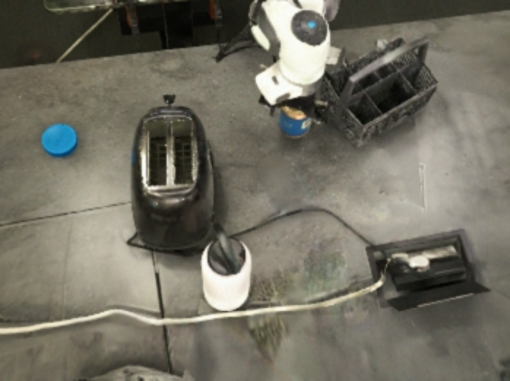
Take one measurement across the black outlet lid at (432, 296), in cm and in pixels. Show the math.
Physical size ≈ 19.6 cm
Edges: (393, 305), (482, 286)
Apparent size = √((482 - 393)² + (305 - 286)²) = 91 px
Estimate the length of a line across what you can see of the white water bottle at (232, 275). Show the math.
Physical size ≈ 8.4 cm
Edges: (203, 275), (249, 275)
Apparent size = 249 - 203 = 46 px
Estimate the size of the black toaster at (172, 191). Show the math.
Physical size ≈ 31.8 cm
Edges: (172, 93), (172, 249)
Apparent size = 249 - 93 = 156 px
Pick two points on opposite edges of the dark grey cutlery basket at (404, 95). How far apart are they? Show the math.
Physical size ≈ 18.2 cm
Edges: (366, 54), (403, 122)
Apparent size = √((403 - 366)² + (122 - 54)²) = 77 px
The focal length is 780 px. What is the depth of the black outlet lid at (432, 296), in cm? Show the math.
Distance = focal length · physical size / apparent size = 780 · 19.6 / 91 = 168.0 cm
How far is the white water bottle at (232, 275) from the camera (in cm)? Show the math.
Distance = focal length · physical size / apparent size = 780 · 8.4 / 46 = 142.4 cm
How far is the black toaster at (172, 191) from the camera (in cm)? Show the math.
Distance = focal length · physical size / apparent size = 780 · 31.8 / 156 = 159.0 cm
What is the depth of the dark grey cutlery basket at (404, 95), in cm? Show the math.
Distance = focal length · physical size / apparent size = 780 · 18.2 / 77 = 184.4 cm
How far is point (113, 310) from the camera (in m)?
1.527
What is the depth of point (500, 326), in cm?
163.5
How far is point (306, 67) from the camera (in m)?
1.431
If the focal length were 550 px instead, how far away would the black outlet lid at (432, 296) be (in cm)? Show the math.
Distance = focal length · physical size / apparent size = 550 · 19.6 / 91 = 118.5 cm
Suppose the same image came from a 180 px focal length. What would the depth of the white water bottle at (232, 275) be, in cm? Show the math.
Distance = focal length · physical size / apparent size = 180 · 8.4 / 46 = 32.9 cm
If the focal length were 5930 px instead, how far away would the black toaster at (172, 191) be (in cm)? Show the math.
Distance = focal length · physical size / apparent size = 5930 · 31.8 / 156 = 1208.8 cm
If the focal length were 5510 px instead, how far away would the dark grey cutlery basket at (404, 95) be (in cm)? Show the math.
Distance = focal length · physical size / apparent size = 5510 · 18.2 / 77 = 1302.4 cm
